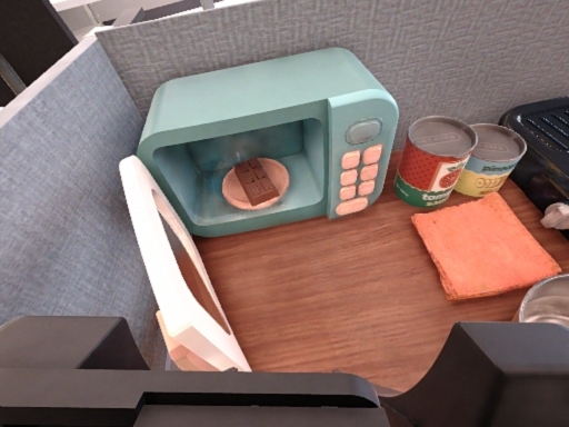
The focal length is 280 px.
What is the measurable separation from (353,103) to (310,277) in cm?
17.3

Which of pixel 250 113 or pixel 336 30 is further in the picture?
pixel 336 30

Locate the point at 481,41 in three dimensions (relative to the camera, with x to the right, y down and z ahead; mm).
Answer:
(215, -187, 308)

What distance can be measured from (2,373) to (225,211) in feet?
0.981

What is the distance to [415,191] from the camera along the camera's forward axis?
0.320 metres

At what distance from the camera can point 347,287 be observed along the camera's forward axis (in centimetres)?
28.7

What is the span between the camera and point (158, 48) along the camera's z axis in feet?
0.860

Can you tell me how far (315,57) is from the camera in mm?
273

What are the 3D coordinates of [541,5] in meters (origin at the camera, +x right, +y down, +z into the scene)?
(0.263, -0.213, 0.289)

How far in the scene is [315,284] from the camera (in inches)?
11.53

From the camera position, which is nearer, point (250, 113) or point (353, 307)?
point (250, 113)

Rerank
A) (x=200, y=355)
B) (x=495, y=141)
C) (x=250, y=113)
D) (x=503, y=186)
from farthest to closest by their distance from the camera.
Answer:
(x=503, y=186) → (x=495, y=141) → (x=250, y=113) → (x=200, y=355)

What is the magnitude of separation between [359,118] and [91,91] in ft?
0.750

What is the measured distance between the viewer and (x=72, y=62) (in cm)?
22.4

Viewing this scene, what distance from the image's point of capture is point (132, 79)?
27.9 cm

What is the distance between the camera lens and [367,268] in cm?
29.7

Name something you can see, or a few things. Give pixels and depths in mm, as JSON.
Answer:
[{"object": "chocolate", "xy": [250, 177], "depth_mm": 325}, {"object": "orange cloth", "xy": [499, 246], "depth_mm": 283}, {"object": "round plate", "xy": [229, 184], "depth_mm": 346}, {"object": "tomato sauce can", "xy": [422, 172], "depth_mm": 296}]

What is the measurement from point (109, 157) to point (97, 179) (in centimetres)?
2.7
